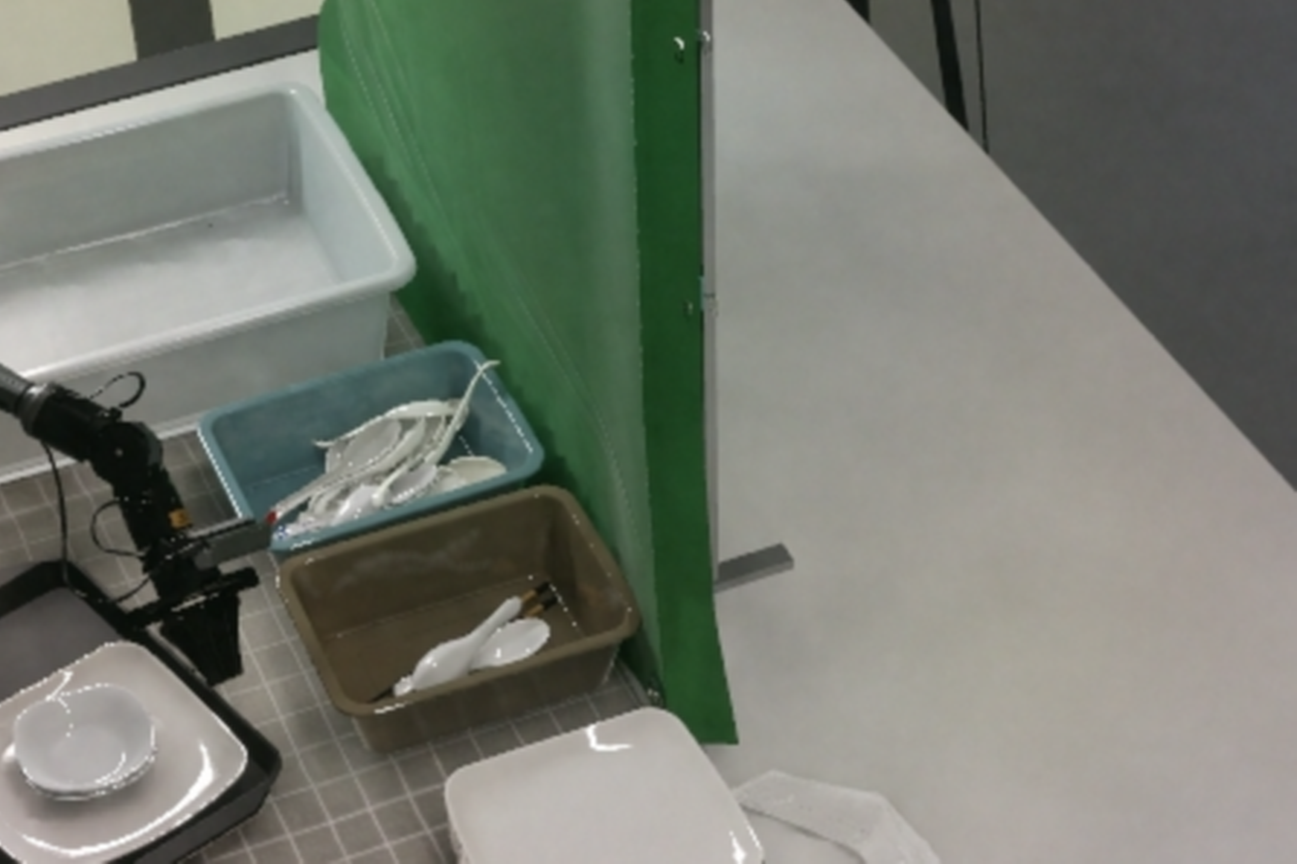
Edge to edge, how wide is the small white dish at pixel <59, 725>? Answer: Best guess: 0.13 m.
